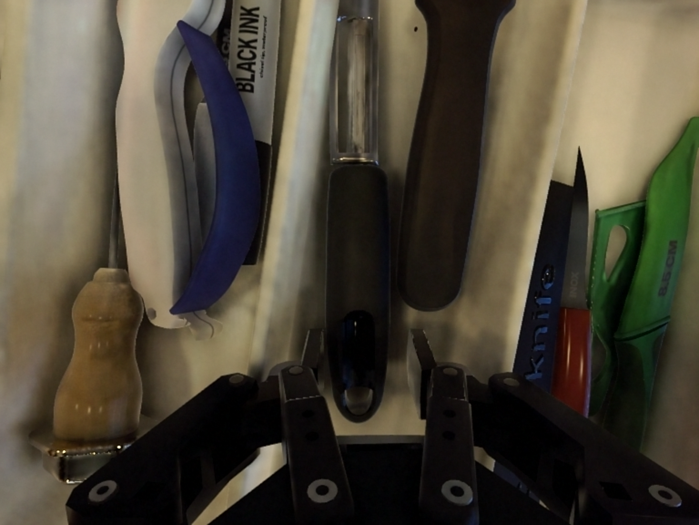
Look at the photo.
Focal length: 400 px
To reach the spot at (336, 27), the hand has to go left.
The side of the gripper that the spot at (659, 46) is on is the right.
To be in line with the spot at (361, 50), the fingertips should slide 0.2 centimeters left.
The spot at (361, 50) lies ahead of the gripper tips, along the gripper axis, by 2.1 centimeters.
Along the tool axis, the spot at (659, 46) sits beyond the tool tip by 3.0 centimeters.
